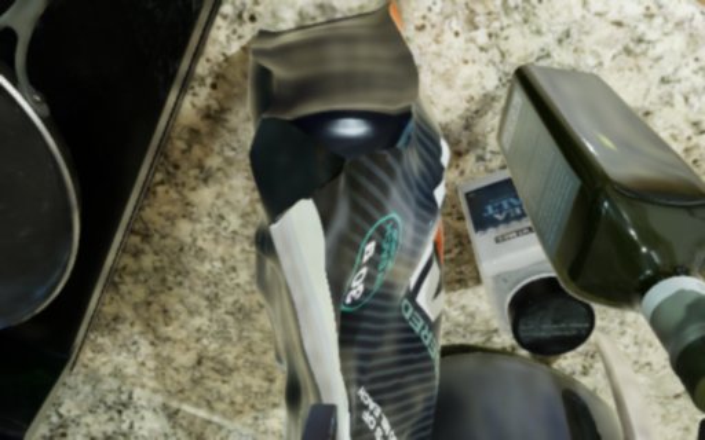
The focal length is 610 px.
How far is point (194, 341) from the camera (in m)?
0.640
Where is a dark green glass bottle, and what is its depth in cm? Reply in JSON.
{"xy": [603, 235], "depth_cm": 30.1}
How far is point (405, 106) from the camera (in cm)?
29.9
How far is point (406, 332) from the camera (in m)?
0.389
